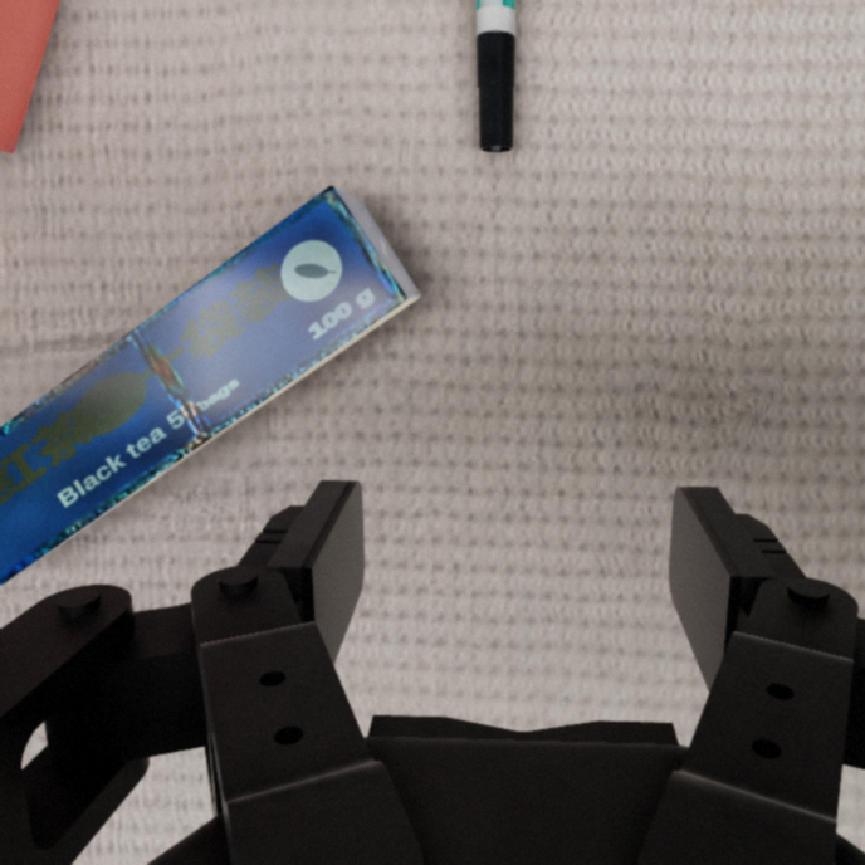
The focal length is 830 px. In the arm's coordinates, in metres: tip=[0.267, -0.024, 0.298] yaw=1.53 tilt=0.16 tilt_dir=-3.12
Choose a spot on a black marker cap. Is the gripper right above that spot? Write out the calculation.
Black marker cap: pixel (502, 101)
Where the gripper would land: (516, 403)
Offset right in the picture ≈ -0.007 m
Offset up in the picture ≈ 0.123 m
Picture right, in the arm's axes = (cos(yaw), sin(yaw)) = (cos(1.53), sin(1.53)) = (0.041, 0.999)
Picture up, in the arm's axes = (-sin(yaw), cos(yaw)) = (-0.999, 0.041)
Move = offset right × picture right + offset up × picture up = -0.007 × (0.041, 0.999) + 0.123 × (-0.999, 0.041) = (-0.123, -0.002) m
New position = tip + move = (0.267, -0.024) + (-0.123, -0.002) = (0.144, -0.026) m
Distance to move = √((-0.123)² + (-0.002)²) = 0.123 m
Lined up (within 0.02 m)? 0.123 ≥ 0.02, so no
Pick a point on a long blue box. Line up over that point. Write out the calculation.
Long blue box: pixel (132, 402)
Where the gripper would land: (516, 403)
Offset right in the picture ≈ -0.144 m
Offset up in the picture ≈ 0.004 m
Picture right, in the arm's axes = (cos(yaw), sin(yaw)) = (cos(1.53), sin(1.53)) = (0.041, 0.999)
Picture up, in the arm's axes = (-sin(yaw), cos(yaw)) = (-0.999, 0.041)
Move = offset right × picture right + offset up × picture up = -0.144 × (0.041, 0.999) + 0.004 × (-0.999, 0.041) = (-0.010, -0.144) m
New position = tip + move = (0.267, -0.024) + (-0.010, -0.144) = (0.257, -0.168) m
Distance to move = √((-0.010)² + (-0.144)²) = 0.144 m
Lined up before moving (within 0.02 m)? 0.144 ≥ 0.02, so no
